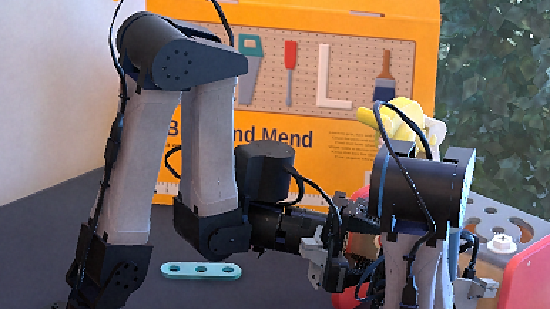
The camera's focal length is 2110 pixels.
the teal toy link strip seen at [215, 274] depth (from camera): 2.70 m
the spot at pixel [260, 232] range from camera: 2.53 m
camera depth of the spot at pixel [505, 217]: 2.56 m
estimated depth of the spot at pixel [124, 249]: 2.43 m
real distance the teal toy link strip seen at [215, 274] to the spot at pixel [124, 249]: 0.29 m
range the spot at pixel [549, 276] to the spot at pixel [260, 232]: 0.35 m
